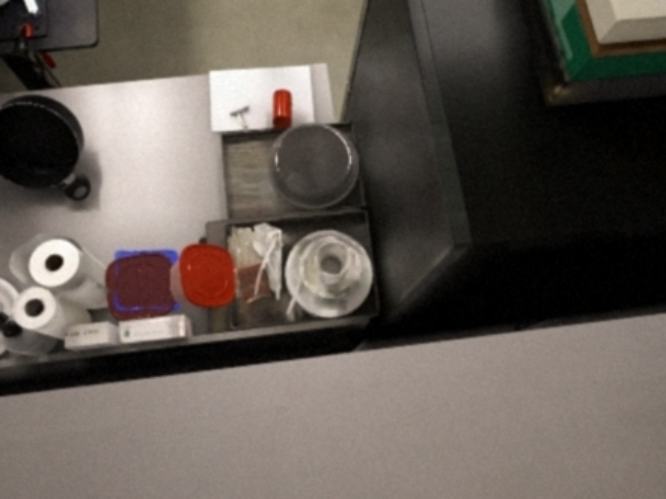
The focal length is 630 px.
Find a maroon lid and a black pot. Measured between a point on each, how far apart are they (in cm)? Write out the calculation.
Maroon lid: pixel (133, 290), depth: about 160.6 cm
Black pot: pixel (53, 145), depth: about 176.7 cm
Difference across the image: about 46.6 cm
Depth difference = 176.7 - 160.6 = 16.1 cm
Distance = sqrt(difference across the image^2 + depth difference^2) = sqrt(46.6^2 + 16.1^2) = 49.3 cm
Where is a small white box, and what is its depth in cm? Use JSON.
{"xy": [91, 336], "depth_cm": 148.5}
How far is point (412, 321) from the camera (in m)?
1.828
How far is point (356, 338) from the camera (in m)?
2.342
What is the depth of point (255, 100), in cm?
187.8
